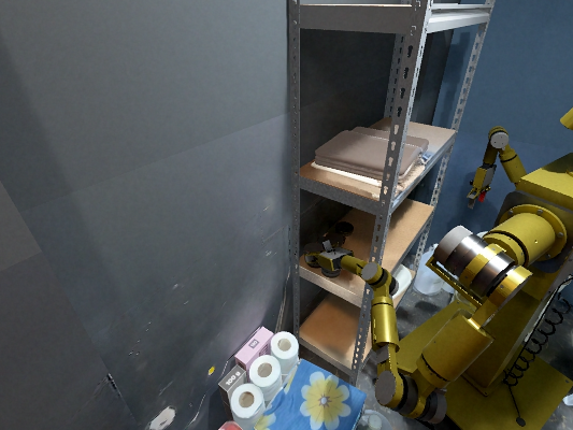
Depth check: which is nearer the camera, the toilet paper roll seen at (247, 414) or point (572, 396)?
Answer: the toilet paper roll seen at (247, 414)
Report the depth value at point (513, 169). Report lengths in cm.
Answer: 125cm
Point (444, 214) is further than point (547, 55) by how much? Report lengths in cm.
Answer: 62cm
What's the depth of point (476, 159) in this frame? Report lengths in cm.
Answer: 167cm
